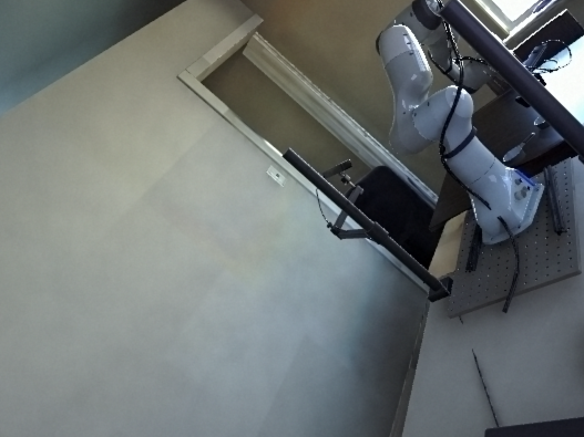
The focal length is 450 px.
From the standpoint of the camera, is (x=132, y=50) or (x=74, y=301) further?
(x=132, y=50)

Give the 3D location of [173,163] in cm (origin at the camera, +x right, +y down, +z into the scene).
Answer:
(-59.8, -27.8, 223.6)

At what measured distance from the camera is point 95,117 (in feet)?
6.894

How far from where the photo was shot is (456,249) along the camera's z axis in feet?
4.737

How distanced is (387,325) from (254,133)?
1.325 metres

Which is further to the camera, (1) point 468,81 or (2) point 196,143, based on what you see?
(2) point 196,143

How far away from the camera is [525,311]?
104.3 cm

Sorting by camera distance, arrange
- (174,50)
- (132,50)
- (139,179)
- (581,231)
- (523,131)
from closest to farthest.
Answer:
(581,231) < (523,131) < (139,179) < (132,50) < (174,50)

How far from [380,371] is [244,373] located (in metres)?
0.804

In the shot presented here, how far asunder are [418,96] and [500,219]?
395 millimetres

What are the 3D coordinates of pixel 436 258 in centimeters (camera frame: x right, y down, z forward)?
(46.2, 12.9, 150.3)

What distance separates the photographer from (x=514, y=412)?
88.5 cm

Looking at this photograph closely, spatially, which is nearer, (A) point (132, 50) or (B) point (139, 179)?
(B) point (139, 179)

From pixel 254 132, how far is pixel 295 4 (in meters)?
1.015

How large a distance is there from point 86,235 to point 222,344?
0.744m

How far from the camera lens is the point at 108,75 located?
224.5cm

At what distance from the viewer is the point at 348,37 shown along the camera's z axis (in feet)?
9.884

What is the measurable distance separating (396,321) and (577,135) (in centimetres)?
199.6

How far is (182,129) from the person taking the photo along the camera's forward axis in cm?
235.9

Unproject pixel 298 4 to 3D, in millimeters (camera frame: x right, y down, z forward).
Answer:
(37, -1405, 2998)

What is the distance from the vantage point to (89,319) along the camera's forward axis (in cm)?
170.3

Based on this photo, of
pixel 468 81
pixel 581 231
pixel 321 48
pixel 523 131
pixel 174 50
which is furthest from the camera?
pixel 321 48

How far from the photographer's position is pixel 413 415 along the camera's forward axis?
1.084 metres
